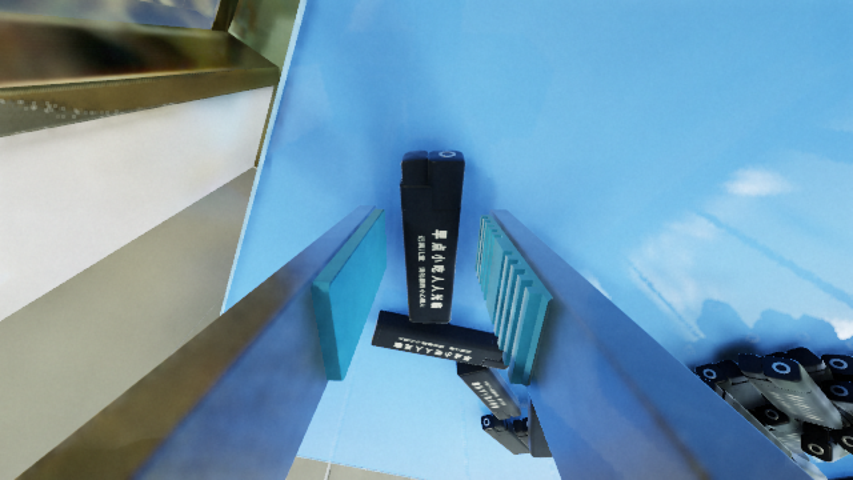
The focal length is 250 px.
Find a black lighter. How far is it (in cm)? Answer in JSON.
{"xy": [436, 175], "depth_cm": 7.3}
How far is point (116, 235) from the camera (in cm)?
56.7
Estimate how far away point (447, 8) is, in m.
0.06
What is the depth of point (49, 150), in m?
0.37
